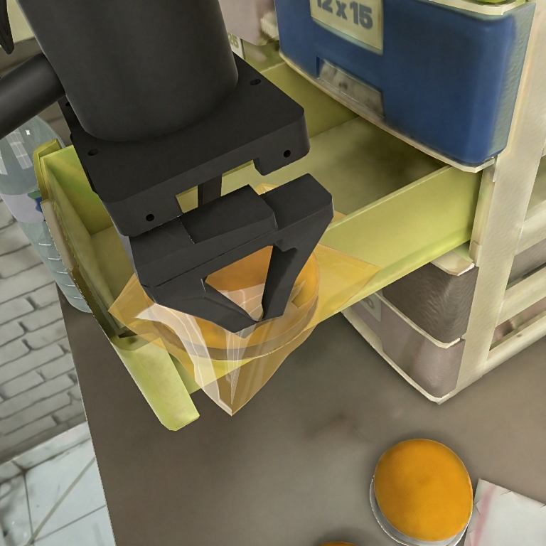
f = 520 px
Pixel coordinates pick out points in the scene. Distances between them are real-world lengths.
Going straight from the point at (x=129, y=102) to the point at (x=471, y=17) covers 20.4 cm.
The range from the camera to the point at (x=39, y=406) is 136.0 cm.
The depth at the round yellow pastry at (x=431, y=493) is 44.4 cm.
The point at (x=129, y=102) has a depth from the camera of 15.2 cm.
